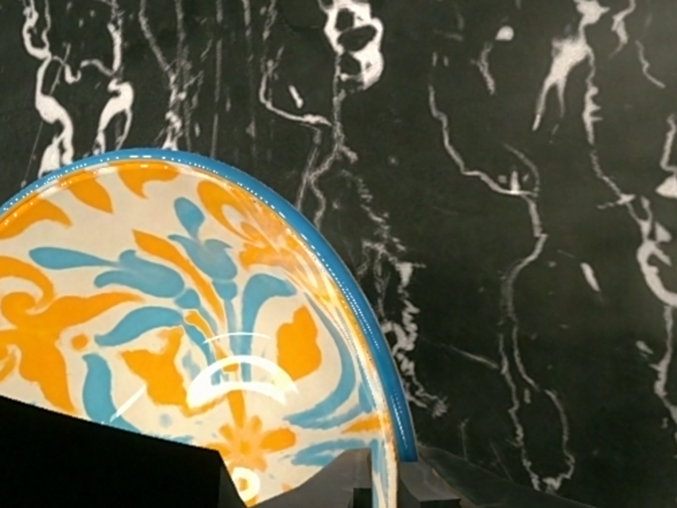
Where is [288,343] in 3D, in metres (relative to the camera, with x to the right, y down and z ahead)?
(-0.011, 0.021, 0.157)

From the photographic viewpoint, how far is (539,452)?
9.02 inches

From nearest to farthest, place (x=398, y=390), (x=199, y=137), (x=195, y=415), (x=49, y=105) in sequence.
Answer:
(x=398, y=390), (x=195, y=415), (x=199, y=137), (x=49, y=105)

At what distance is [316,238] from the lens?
4.17 inches

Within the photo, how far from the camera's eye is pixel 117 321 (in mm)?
167

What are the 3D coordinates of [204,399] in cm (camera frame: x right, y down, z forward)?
(-3.2, 3.5, 16.6)

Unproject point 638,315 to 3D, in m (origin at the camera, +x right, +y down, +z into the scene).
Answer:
(0.100, 0.020, 0.218)

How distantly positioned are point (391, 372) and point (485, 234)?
0.154m

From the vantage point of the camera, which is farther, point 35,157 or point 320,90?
point 35,157

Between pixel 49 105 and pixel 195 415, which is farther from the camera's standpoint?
pixel 49 105

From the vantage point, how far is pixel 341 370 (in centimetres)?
14.7

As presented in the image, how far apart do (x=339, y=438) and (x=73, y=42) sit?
0.283 metres

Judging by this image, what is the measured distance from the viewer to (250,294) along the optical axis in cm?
15.8

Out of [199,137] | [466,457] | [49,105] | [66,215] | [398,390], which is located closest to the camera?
[398,390]

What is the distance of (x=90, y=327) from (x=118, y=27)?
21.9 centimetres

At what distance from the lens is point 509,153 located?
9.49 inches

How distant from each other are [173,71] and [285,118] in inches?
2.69

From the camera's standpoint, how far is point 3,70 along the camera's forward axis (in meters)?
0.368

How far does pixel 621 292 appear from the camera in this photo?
221 millimetres

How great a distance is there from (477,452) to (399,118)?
0.128 metres

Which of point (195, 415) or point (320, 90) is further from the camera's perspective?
point (320, 90)

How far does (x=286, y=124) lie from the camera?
0.934 feet

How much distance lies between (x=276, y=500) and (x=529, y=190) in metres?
0.194
